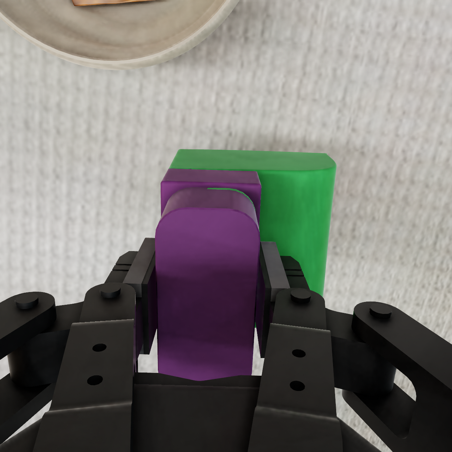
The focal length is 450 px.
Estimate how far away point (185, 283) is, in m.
0.12
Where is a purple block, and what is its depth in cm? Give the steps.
Position in the image: (214, 233)
Endpoints: (155, 273), (258, 277)
Span in the image = √((258 - 155)² + (277 - 273)²) = 103 px
Real span ≈ 2.8 cm
Depth = focal length · real span / span in the image = 450 · 2.8 / 103 = 12.2 cm
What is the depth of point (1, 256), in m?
0.25
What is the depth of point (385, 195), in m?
0.24
